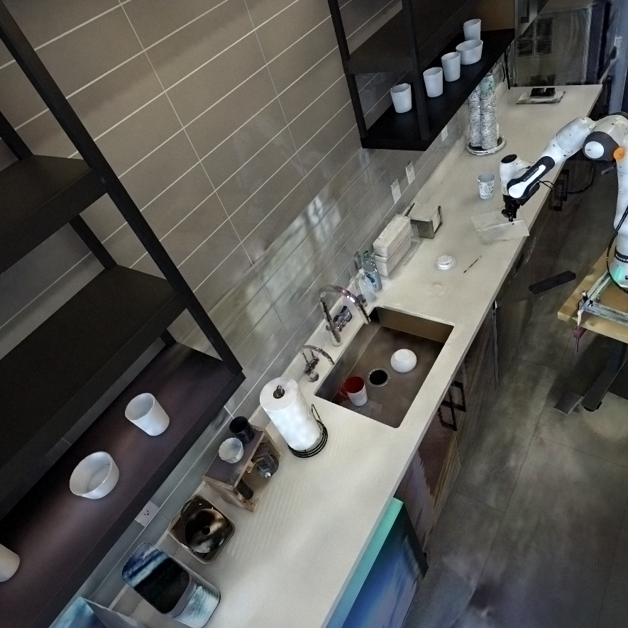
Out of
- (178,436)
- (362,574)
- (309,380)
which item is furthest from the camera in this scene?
(309,380)

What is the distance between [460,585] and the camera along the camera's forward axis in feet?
6.98

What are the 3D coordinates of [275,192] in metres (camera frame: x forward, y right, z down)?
(1.716, -0.138, -0.437)

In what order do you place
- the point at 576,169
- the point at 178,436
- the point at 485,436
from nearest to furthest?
1. the point at 178,436
2. the point at 485,436
3. the point at 576,169

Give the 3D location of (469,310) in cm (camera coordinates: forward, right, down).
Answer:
(207.8, 68.4, -1.5)

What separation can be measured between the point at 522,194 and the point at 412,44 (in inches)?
32.00

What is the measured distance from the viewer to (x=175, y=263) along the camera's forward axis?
1442 mm

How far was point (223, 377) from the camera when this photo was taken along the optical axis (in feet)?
4.31

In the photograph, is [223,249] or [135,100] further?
[223,249]

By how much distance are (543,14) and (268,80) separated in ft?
7.97

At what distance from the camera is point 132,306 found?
3.636 ft

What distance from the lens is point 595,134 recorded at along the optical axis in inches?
66.21

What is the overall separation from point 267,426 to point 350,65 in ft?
4.82

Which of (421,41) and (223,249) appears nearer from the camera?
(223,249)

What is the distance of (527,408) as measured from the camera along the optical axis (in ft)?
8.53

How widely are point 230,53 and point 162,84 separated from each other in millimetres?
269

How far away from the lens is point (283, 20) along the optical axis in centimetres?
155.5

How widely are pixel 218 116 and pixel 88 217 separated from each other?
0.51m

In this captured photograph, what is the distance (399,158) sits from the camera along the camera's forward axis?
237.5cm

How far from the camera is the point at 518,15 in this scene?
2.36m

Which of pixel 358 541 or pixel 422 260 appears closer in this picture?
pixel 358 541

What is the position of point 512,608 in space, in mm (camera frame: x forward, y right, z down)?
(2014, 847, 1255)

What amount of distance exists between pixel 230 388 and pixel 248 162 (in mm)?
753
